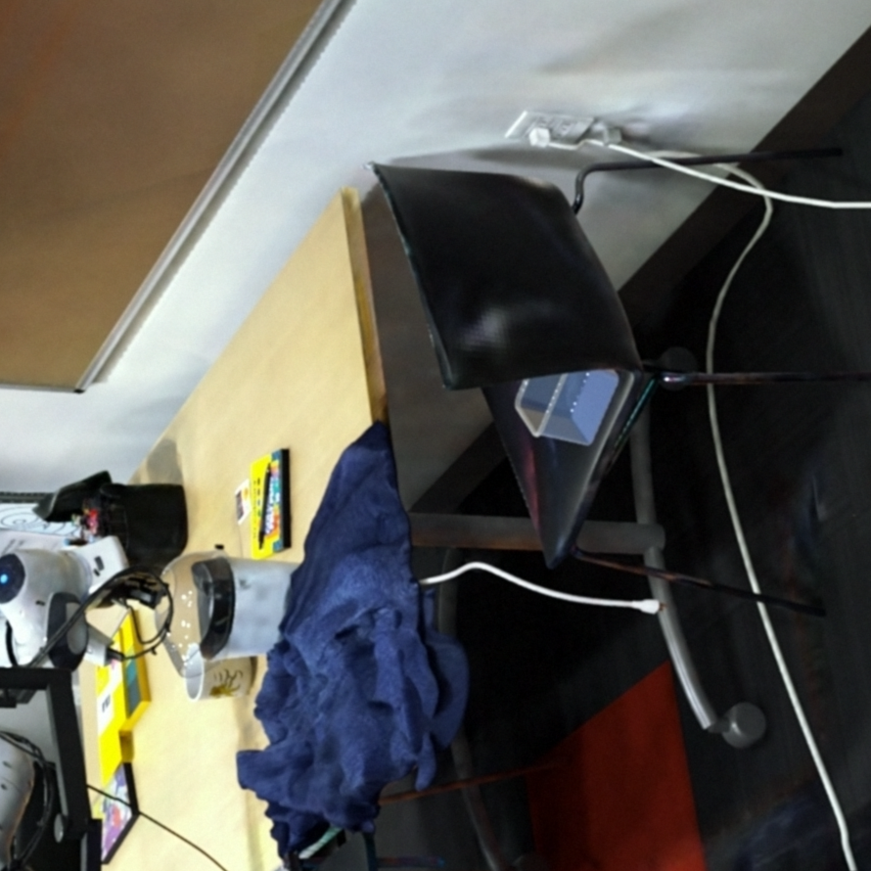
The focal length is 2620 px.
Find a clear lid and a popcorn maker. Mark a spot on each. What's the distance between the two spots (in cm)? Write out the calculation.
Clear lid: pixel (197, 583), depth ≈ 380.3 cm
Popcorn maker: pixel (269, 599), depth ≈ 383.3 cm
Offset in the image plane ≈ 10.6 cm
Depth offset = 383.3 - 380.3 = 3.0 cm
Distance = √(offset in the image plane² + depth offset²) = √(10.6² + 3.0²) = 11.0 cm
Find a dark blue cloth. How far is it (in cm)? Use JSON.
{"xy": [328, 720], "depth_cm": 376.1}
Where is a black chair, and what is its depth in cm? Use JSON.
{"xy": [548, 315], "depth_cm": 364.9}
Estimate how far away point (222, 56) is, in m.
3.71
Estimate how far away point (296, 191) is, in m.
4.11
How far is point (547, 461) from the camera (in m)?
3.98
